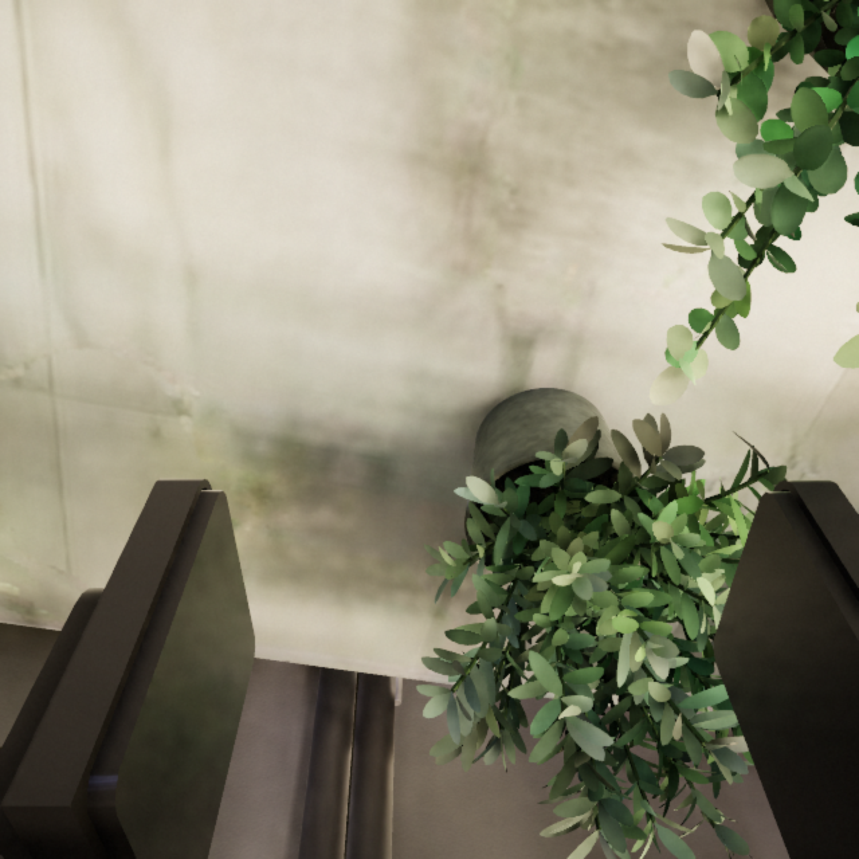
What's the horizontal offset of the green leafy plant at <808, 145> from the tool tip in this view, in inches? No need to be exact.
2 to the right

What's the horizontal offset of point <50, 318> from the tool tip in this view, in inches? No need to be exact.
6 to the left

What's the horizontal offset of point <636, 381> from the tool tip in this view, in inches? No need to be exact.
3 to the right

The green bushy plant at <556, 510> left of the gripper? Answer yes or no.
no

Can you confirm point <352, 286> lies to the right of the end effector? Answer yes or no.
no

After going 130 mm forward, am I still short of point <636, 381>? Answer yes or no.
yes

